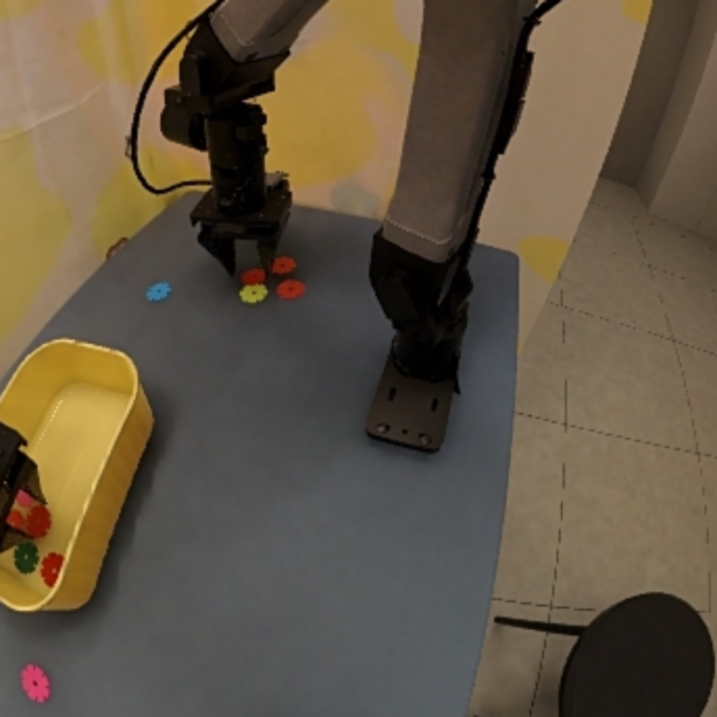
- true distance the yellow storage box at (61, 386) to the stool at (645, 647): 34.5 in
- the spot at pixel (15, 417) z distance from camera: 11.9 in
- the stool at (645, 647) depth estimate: 16.0 in
